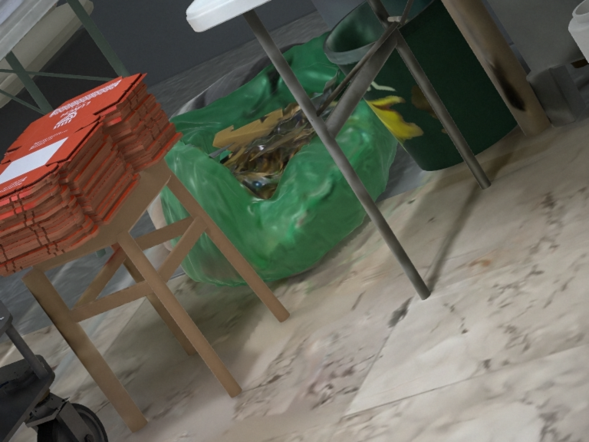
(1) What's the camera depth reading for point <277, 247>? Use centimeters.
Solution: about 461 centimeters
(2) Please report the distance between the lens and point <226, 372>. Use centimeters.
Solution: about 430 centimeters
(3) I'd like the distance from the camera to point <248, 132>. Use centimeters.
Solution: about 500 centimeters
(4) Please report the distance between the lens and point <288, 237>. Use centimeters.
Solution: about 458 centimeters
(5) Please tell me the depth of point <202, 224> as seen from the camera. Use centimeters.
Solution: about 441 centimeters
